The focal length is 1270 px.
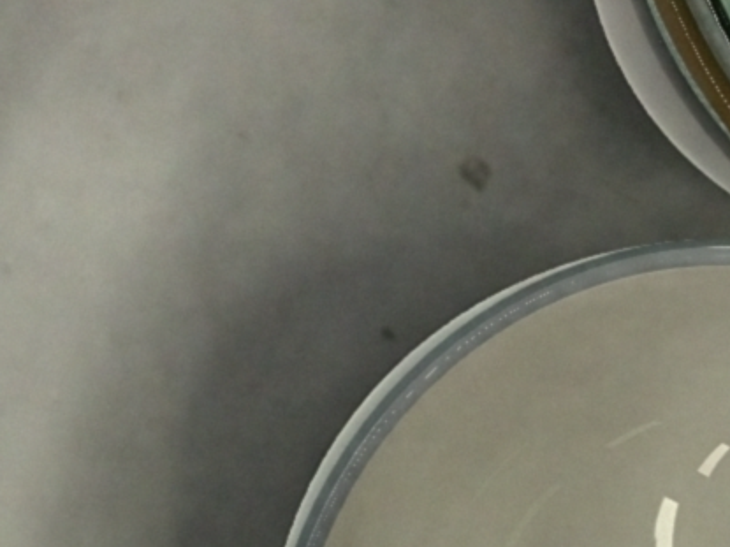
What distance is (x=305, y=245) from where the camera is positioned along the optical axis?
0.210 m

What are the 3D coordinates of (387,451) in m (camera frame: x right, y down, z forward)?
(0.003, 0.026, 0.182)

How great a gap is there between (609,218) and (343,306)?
48 millimetres

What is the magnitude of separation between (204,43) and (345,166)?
3.0 centimetres

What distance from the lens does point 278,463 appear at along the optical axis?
209 mm

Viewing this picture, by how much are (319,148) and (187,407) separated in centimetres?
4.8

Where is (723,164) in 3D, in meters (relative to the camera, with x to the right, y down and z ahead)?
(0.048, -0.015, 0.169)

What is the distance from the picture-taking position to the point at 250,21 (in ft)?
0.688

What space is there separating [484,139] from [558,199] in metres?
0.016

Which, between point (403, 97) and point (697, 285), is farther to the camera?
point (403, 97)

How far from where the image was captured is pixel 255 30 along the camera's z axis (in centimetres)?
21.0

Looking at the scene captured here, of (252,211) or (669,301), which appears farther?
(252,211)

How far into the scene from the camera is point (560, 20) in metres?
0.216

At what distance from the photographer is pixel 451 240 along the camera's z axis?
21.3 centimetres

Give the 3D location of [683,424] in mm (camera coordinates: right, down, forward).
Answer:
(52, 25, 204)

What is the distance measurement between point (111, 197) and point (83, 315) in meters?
0.019

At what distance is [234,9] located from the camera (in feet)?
0.687

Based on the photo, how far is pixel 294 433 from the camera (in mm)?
210

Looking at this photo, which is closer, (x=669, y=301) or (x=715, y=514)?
(x=669, y=301)

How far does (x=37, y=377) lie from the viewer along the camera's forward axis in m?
0.205
